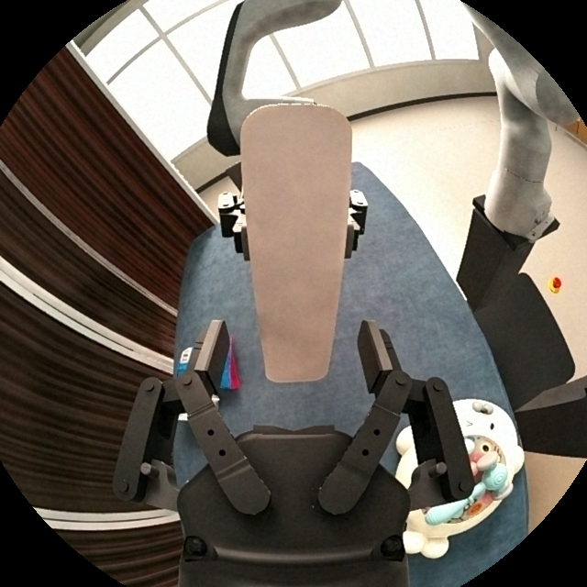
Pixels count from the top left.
The lateral shift required before the jaws line up with the surface at [410, 327] is 8.2 inches to the right.
The lateral shift required before the jaws line up with the surface at [353, 263] is 5.2 inches to the right.
The lateral shift required before the jaws line up with the surface at [360, 308] is 5.1 inches to the right.
Counting only the direction the gripper points, the beige long case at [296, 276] is ahead of the jaw tips by 0.6 inches.
Along the camera's viewing axis, the surface at [410, 327] is 14.8 inches out.
The forward distance from the fingertips along the gripper's pointing direction to the surface at [360, 308] is 9.3 inches.
